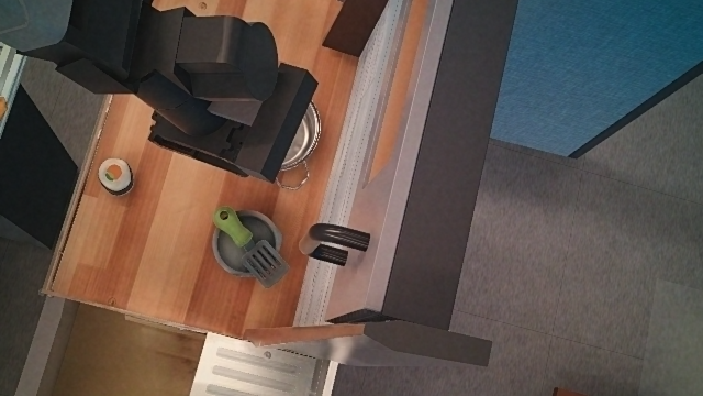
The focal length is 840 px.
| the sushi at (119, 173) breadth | 4.0 centimeters |
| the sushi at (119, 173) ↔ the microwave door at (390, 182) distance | 49.3 centimeters |
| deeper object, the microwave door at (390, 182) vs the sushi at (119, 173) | the sushi |
